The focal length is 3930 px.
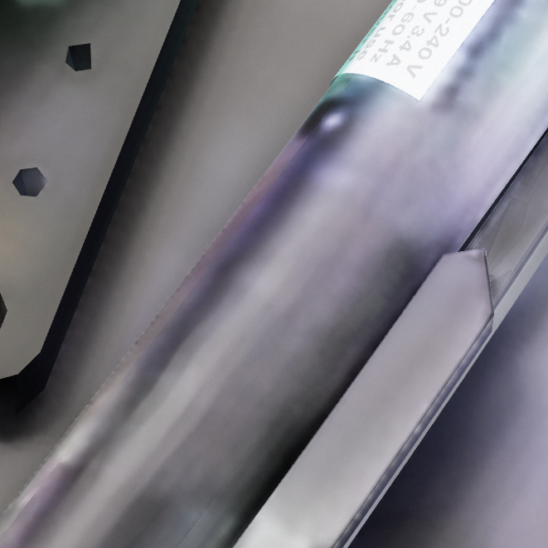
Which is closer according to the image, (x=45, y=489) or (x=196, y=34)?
(x=45, y=489)

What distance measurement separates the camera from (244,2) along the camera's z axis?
703mm

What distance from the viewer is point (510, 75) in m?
0.662

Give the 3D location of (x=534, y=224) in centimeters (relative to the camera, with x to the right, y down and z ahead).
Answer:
(4.4, -0.8, 66.8)

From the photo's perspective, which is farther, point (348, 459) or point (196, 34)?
point (196, 34)

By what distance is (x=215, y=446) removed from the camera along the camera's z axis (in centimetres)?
63.3

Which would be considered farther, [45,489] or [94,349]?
[94,349]

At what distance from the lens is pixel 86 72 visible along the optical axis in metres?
0.678

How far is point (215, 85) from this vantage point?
0.696m

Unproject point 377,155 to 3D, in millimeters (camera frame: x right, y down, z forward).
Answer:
(17, -20, 652)

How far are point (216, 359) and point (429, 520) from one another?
0.052 m

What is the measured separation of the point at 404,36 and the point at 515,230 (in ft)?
0.124

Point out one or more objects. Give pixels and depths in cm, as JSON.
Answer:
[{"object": "dark grey cylinder", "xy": [262, 375], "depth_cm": 63.7}]

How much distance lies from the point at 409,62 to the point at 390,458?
0.068m

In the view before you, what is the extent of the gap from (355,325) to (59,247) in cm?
5.5

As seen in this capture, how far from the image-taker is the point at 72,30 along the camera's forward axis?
68.2cm

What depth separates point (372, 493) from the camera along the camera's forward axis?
63.9cm

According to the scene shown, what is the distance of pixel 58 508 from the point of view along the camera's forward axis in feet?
2.060
